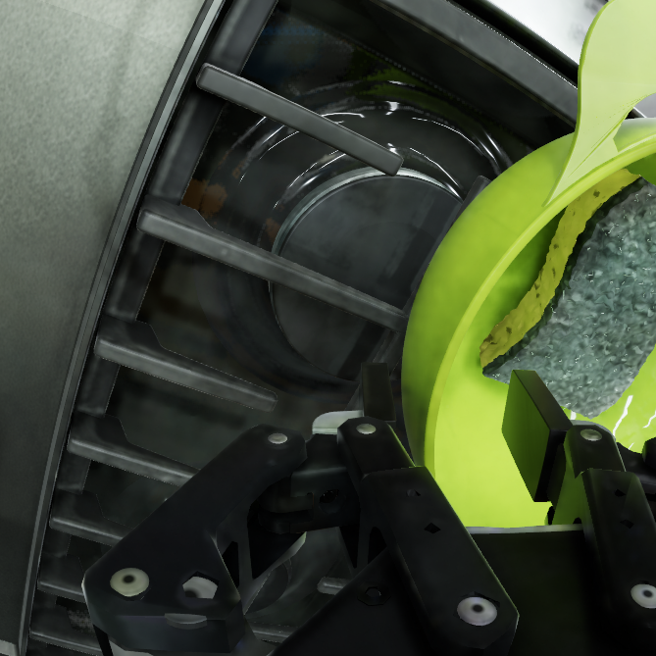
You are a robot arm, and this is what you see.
Say the depth of point 218,618. (Unit: cm) Leave out the unit.
Answer: 7.1
Say the depth of point 289,295. (Unit: cm) Leave out the unit.
Answer: 28.0
Say the depth of point 270,230. (Unit: cm) Leave out the unit.
Answer: 28.2
Say the depth of point 50,330. (Unit: cm) Leave out the unit.
Answer: 23.6
Say the depth of point 596,186. (Unit: cm) Leave out the unit.
Answer: 20.1
Say the depth of point 633,250. (Unit: cm) Leave out the unit.
Answer: 19.7
Measure the straight-line distance from point 108,264 to point 596,186. (Unit: cm) Leave out the unit.
Answer: 19.2
Let me know the depth of point 108,264. (Unit: cm) Leave out the unit.
Answer: 22.0
